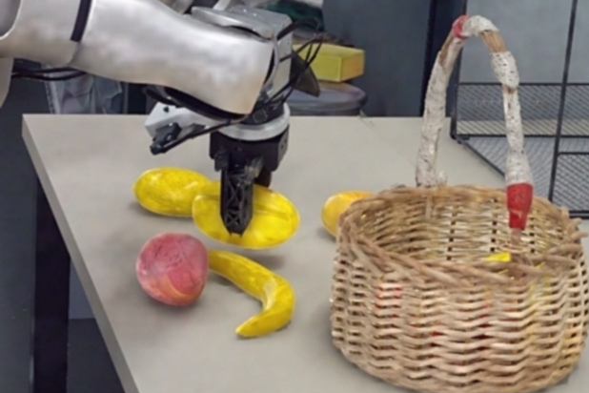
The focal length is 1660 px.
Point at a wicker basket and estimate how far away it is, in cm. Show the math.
Position in the image: (516, 369)
Opposite edges: (348, 206), (565, 206)
Size in the image = 565 - 348 = 217 px
Actual size ≈ 17.5 cm
Distance = focal length · actual size / size in the image = 1660 · 17.5 / 217 = 133.9 cm
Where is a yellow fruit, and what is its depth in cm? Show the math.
Position in the image: (181, 193)
Opposite edges: (165, 214), (174, 168)
Size in the image = √((174 - 165)² + (214 - 168)²) = 47 px
Actual size ≈ 4.5 cm
Distance = focal length · actual size / size in the image = 1660 · 4.5 / 47 = 158.9 cm
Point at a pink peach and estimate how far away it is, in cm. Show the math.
Position in the image: (168, 263)
Opposite edges: (165, 303), (179, 232)
Size in the image = √((179 - 165)² + (303 - 232)²) = 72 px
Actual size ≈ 5.8 cm
Distance = focal length · actual size / size in the image = 1660 · 5.8 / 72 = 133.7 cm
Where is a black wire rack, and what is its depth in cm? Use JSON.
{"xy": [559, 119], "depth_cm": 163.1}
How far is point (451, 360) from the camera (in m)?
1.216
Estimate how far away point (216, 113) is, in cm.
115.3
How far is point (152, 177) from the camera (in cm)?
156.5
